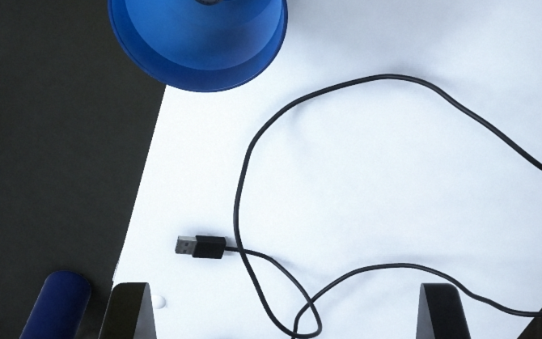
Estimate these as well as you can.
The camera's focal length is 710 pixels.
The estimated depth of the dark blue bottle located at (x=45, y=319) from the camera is 127 cm.
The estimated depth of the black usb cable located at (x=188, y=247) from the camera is 47 cm.
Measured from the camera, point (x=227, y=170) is 45 cm away.
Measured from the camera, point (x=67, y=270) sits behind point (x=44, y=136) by 18 cm.
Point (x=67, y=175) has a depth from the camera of 124 cm.
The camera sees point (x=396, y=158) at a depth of 43 cm.
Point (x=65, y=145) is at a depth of 120 cm.
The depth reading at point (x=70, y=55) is 110 cm.
